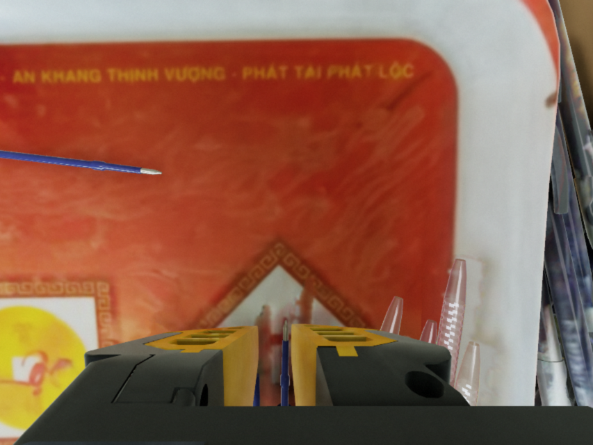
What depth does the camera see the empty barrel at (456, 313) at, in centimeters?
It's about 12.1 cm away.
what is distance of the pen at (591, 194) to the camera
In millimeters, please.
Approximately 122 mm.
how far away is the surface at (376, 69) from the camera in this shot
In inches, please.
That's 4.9 in.
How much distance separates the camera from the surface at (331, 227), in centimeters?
Roughly 12.9 cm.
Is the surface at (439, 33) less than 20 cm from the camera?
Yes.
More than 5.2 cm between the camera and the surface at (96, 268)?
Yes.
